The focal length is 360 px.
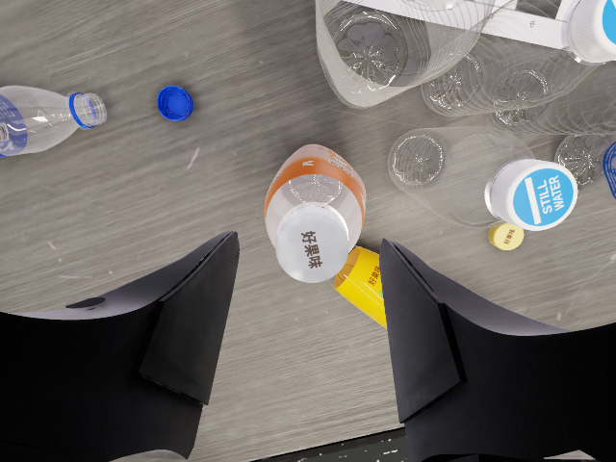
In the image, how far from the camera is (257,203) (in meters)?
0.366

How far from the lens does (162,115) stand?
34.5 cm

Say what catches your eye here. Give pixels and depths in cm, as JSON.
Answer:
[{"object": "blue bottle cap", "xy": [172, 98], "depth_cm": 34.0}, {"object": "clear soda bottle", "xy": [57, 116], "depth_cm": 30.6}]

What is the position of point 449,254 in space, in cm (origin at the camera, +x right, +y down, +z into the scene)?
(14.7, 2.5, 37.4)

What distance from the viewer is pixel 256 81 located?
1.098 feet

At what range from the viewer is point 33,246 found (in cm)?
38.6

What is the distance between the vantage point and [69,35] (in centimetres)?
32.9

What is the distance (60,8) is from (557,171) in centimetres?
41.2

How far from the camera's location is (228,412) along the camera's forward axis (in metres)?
0.435

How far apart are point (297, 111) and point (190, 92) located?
104 millimetres

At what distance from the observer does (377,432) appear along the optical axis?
1.502 feet

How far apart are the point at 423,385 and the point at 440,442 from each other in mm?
13

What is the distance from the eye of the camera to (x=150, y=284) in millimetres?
89

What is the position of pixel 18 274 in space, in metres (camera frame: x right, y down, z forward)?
(-0.319, 0.048, 0.395)

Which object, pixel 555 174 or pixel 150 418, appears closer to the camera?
pixel 150 418

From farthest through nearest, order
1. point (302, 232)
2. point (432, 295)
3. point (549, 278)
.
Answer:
point (549, 278)
point (302, 232)
point (432, 295)

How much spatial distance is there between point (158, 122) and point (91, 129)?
2.64 inches

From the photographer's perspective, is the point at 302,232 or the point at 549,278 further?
the point at 549,278
